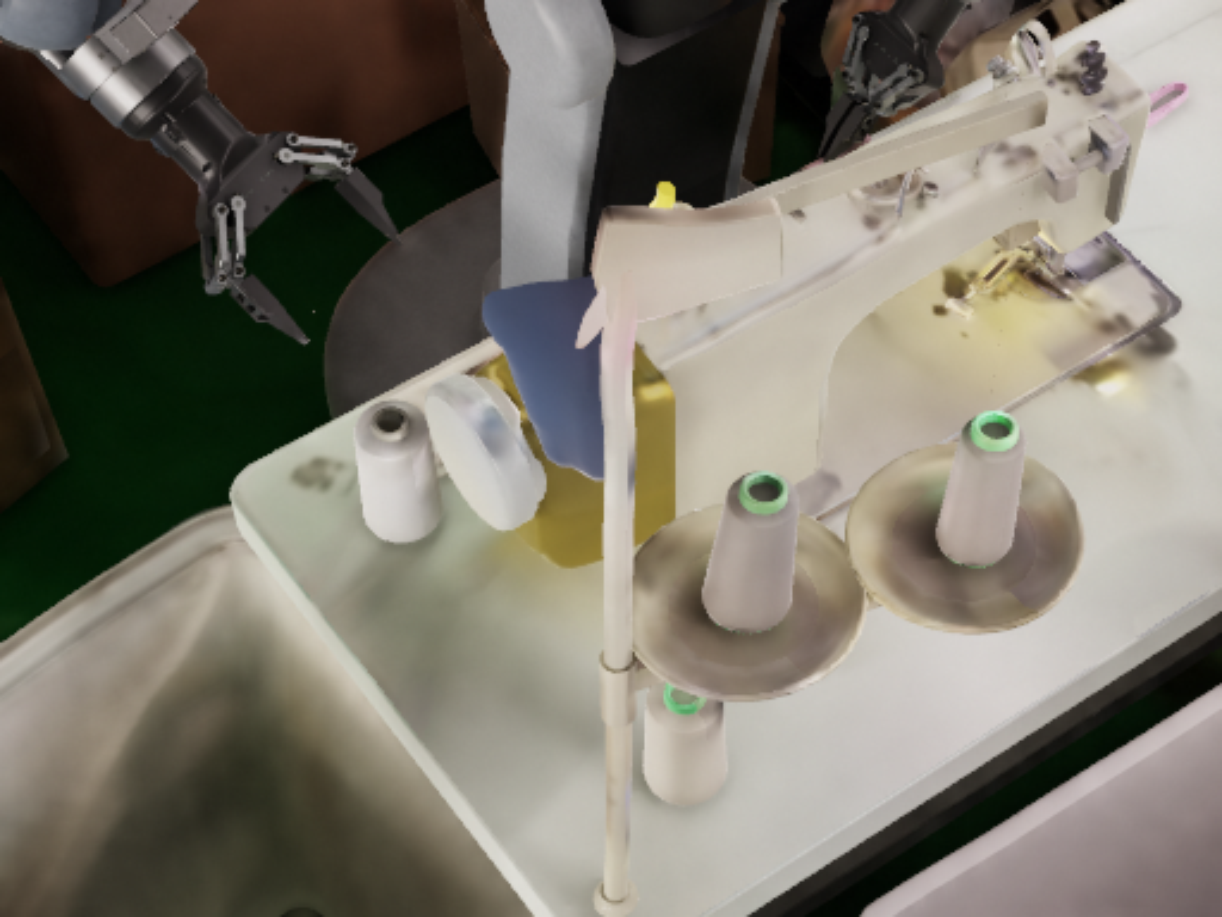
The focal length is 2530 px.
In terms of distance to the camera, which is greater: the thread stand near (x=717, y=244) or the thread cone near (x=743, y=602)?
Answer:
The thread cone
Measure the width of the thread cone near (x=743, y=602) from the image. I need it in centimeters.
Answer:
~5 cm
